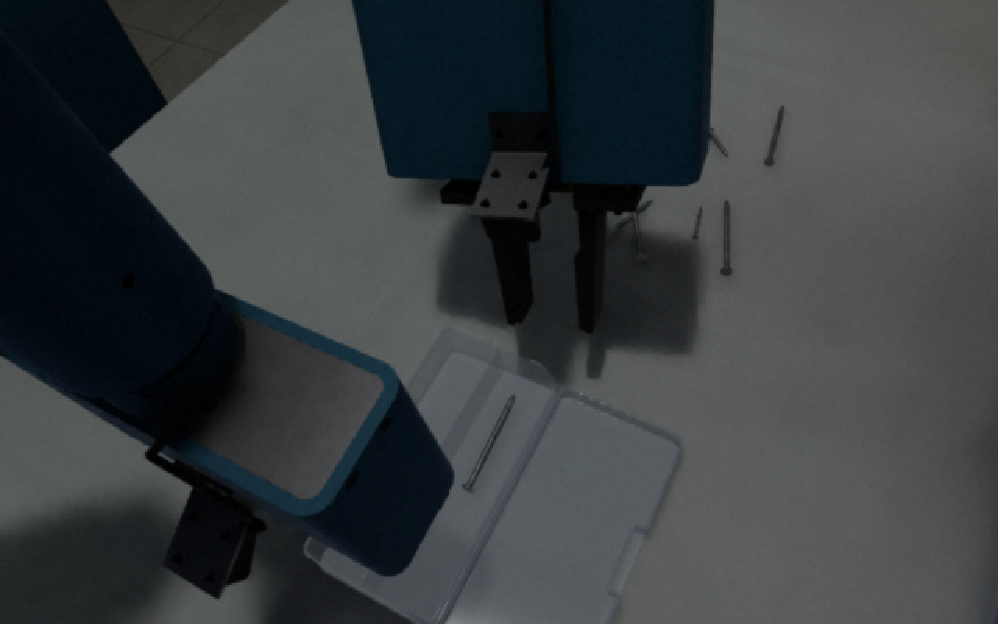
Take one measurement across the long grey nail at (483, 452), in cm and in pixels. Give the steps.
Real span ~ 5.5 cm
Opposite edges: (466, 491), (508, 399)
Span in pixels = sqrt((508 - 466)**2 + (491 - 399)**2) = 101 px
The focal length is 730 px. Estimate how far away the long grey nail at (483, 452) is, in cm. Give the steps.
Depth = focal length * real span / span in pixels = 730 * 5.5 / 101 = 39.8 cm
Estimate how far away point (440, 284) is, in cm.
44.2
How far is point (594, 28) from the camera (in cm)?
26.8
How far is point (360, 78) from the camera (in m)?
0.56
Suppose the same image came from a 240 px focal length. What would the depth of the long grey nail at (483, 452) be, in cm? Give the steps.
Depth = focal length * real span / span in pixels = 240 * 5.5 / 101 = 13.1 cm
